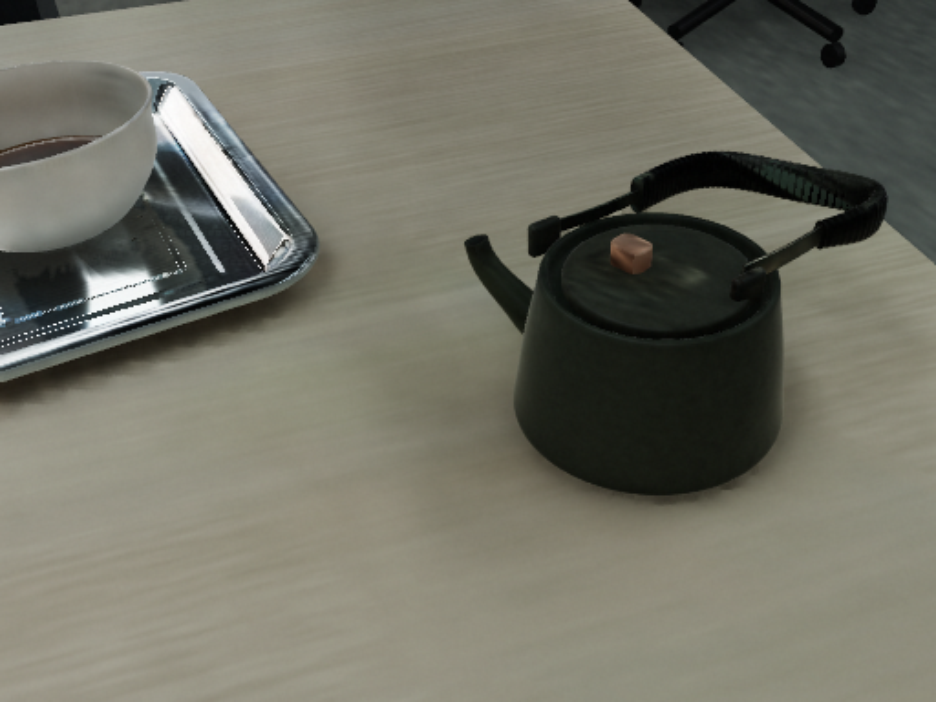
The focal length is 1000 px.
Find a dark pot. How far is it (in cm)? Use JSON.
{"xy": [584, 399], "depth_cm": 32.1}
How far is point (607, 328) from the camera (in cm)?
31.5
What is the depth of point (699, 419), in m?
0.32
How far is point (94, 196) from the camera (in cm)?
43.9
